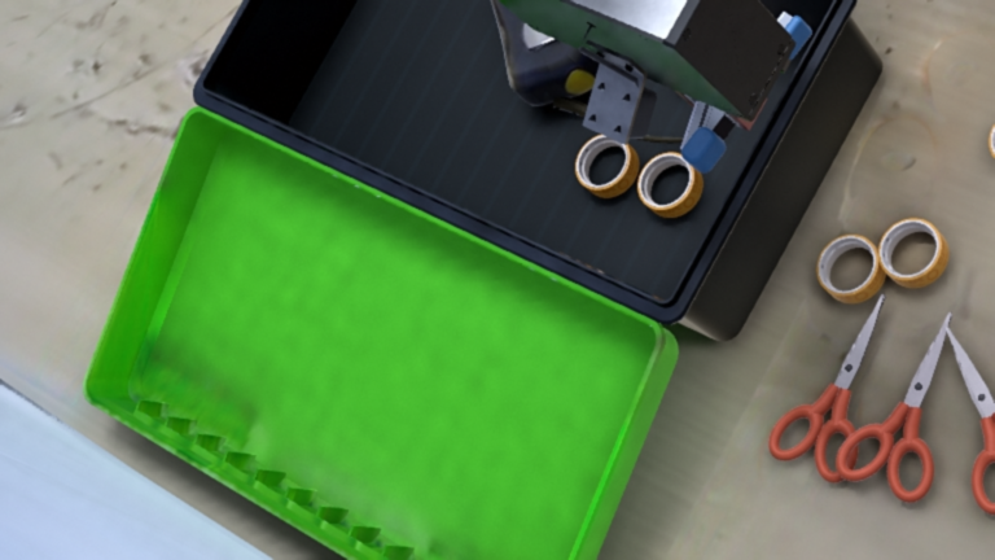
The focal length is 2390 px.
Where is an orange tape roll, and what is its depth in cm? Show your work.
Pixel: (933, 270)
Edge pixels: (888, 228), (937, 277)
Size in pixels = √((937 - 888)² + (277 - 228)²) = 69 px
Actual size ≈ 3.7 cm
Depth = focal length · actual size / size in pixels = 2390 · 3.7 / 69 = 128.2 cm
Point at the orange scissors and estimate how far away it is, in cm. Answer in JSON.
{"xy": [989, 507], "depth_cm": 117.9}
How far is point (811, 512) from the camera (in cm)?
123.0
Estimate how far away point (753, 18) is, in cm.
107.2
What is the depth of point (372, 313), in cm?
137.2
